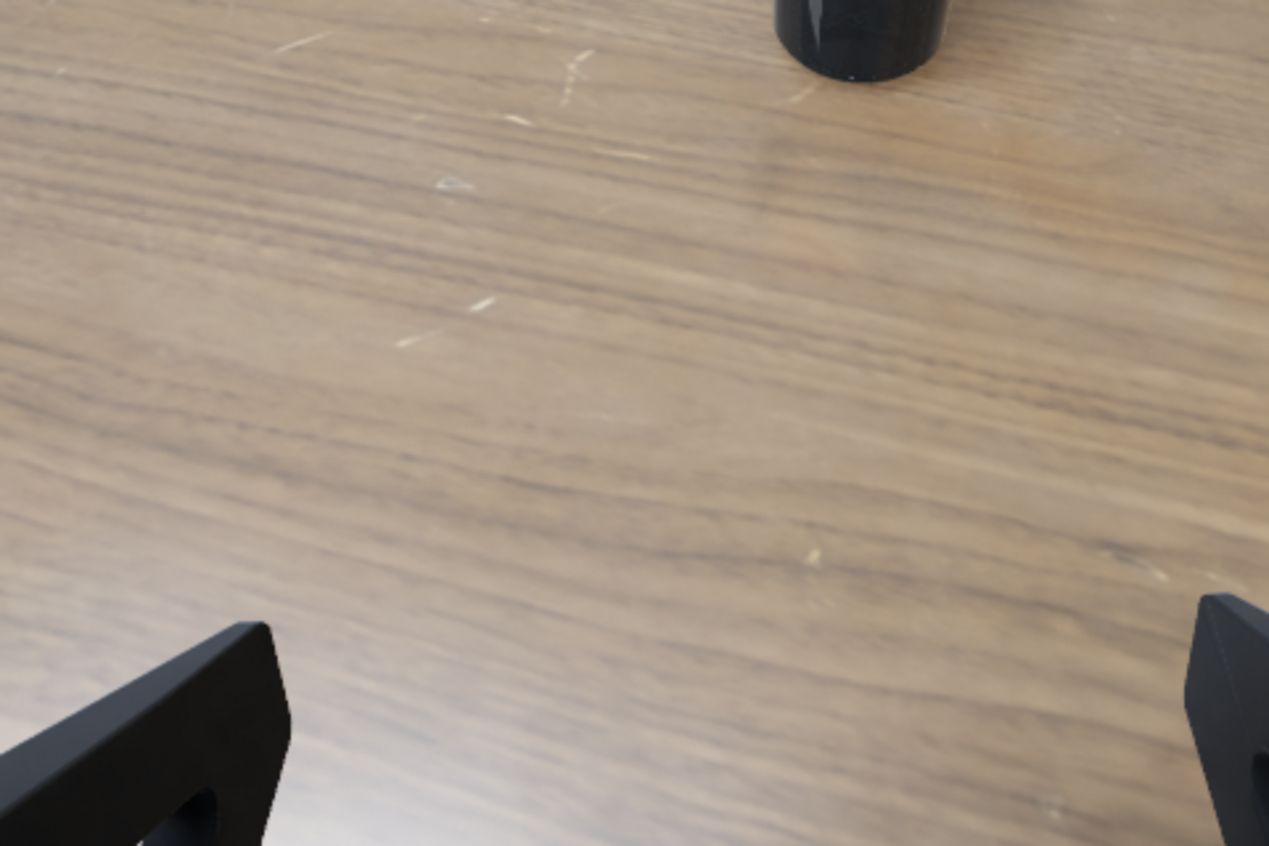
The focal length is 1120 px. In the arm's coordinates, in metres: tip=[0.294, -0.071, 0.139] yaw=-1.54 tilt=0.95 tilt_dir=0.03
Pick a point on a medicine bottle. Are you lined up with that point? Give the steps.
Medicine bottle: at (881, 11)
Spot straight below the gripper: (750, 792)
Gap right in the picture ≈ 0.034 m
Gap up in the picture ≈ 0.163 m
Picture right, in the arm's axes = (cos(yaw), sin(yaw)) = (cos(-1.54), sin(-1.54)) = (0.031, -1.000)
Picture up, in the arm's axes = (-sin(yaw), cos(yaw)) = (1.000, 0.031)
Move = gap right × picture right + gap up × picture up = 0.034 × (0.031, -1.000) + 0.163 × (1.000, 0.031) = (0.164, -0.029) m
New position = tip + move = (0.294, -0.071) + (0.164, -0.029) = (0.458, -0.100) m
Length of the move = √(0.164² + (-0.029)²) = 0.167 m
Lined up (within 0.02 m)? 0.167 ≥ 0.02, so no
